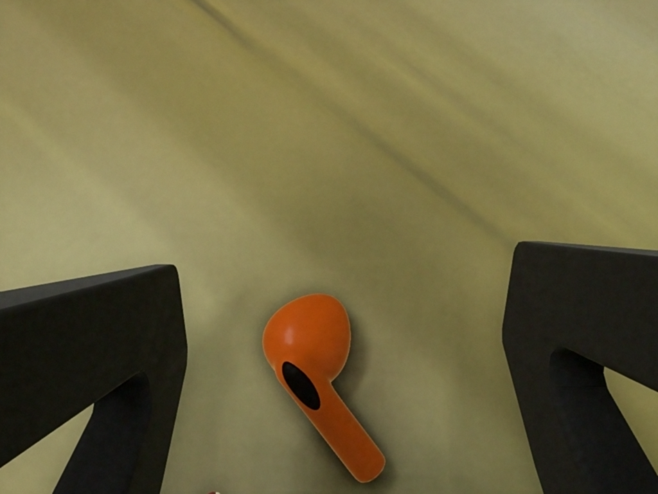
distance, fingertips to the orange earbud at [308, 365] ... 0.026 m
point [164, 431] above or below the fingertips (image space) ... below
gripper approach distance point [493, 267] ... 0.038 m
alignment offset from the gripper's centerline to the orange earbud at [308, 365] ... left by 0.005 m, down by 0.021 m
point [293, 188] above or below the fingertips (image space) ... above
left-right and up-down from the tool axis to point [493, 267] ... right by 0.032 m, down by 0.015 m
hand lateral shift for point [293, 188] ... left by 0.010 m
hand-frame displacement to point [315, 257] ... left by 0.005 m, down by 0.013 m, forward by 0.040 m
